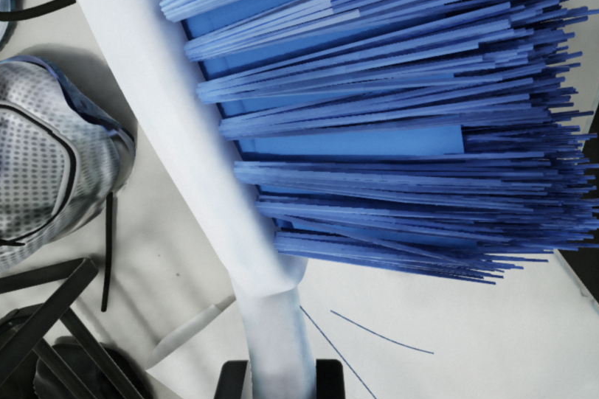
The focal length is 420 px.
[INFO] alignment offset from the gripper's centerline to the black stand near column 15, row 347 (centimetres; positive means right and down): (-16.3, 9.3)
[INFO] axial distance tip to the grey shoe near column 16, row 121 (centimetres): 12.7
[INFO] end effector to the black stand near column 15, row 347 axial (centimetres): 10.3
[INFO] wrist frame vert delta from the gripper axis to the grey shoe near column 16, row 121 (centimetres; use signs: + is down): -3.3
